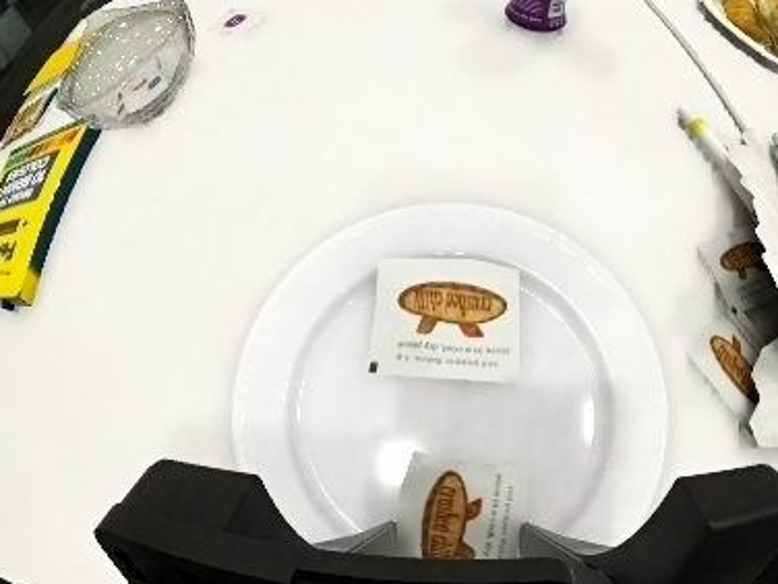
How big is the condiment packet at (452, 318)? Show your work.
Physical size ≈ 6.1 cm
Opposite edges: (374, 314), (518, 323)
Size in pixels = √((518 - 374)² + (323 - 314)²) = 144 px
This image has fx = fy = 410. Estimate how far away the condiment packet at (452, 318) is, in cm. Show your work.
Depth = focal length × physical size / size in pixels = 410 × 6.1 / 144 = 17.4 cm
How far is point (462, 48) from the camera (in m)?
0.234
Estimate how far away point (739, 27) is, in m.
0.251
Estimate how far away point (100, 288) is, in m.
0.185
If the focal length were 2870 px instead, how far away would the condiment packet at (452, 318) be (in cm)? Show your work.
Depth = focal length × physical size / size in pixels = 2870 × 6.1 / 144 = 121.6 cm
